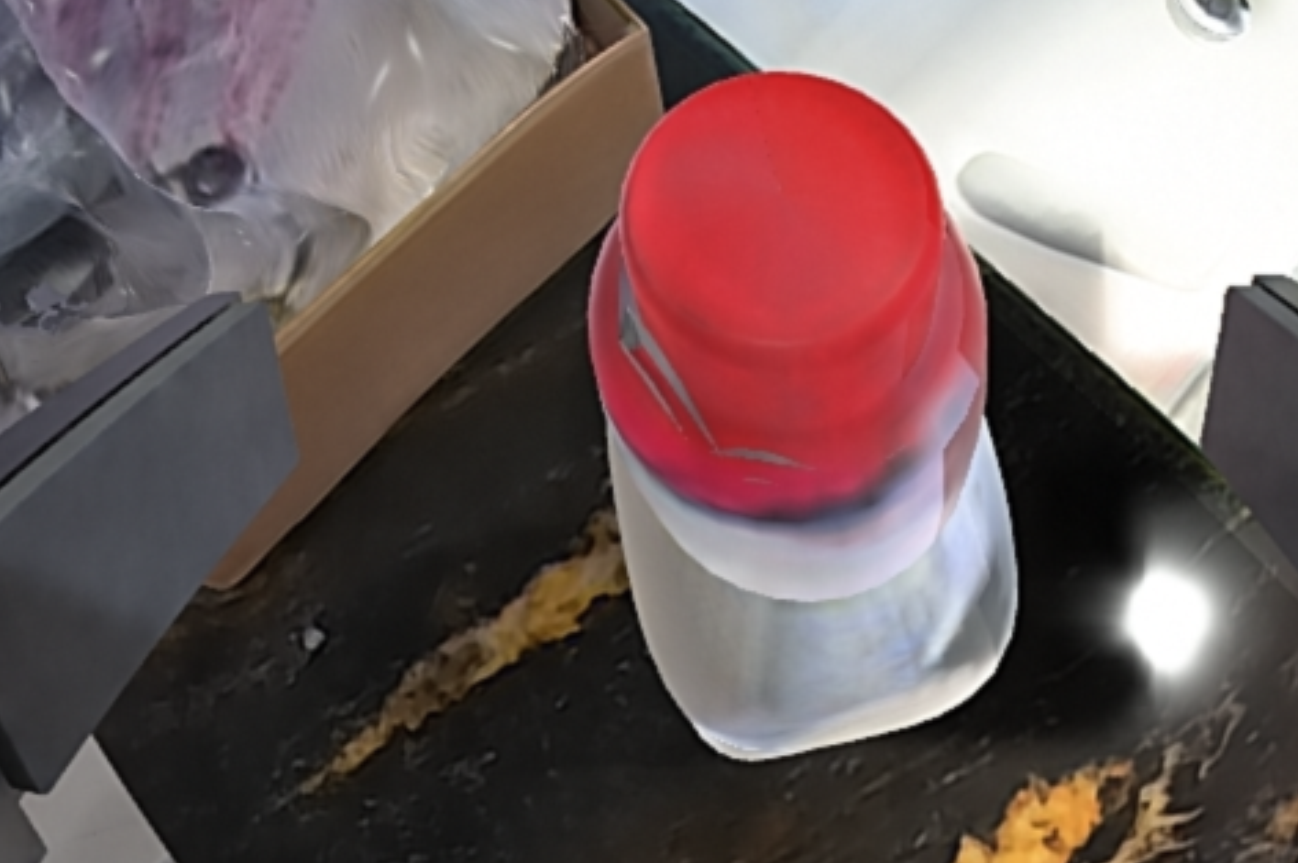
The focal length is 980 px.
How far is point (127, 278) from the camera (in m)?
0.294
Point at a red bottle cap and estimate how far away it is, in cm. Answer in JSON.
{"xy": [840, 229], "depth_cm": 6.5}
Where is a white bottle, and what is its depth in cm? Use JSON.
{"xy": [710, 630], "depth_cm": 10.9}
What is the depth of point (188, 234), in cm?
29.6
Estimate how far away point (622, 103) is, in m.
0.305
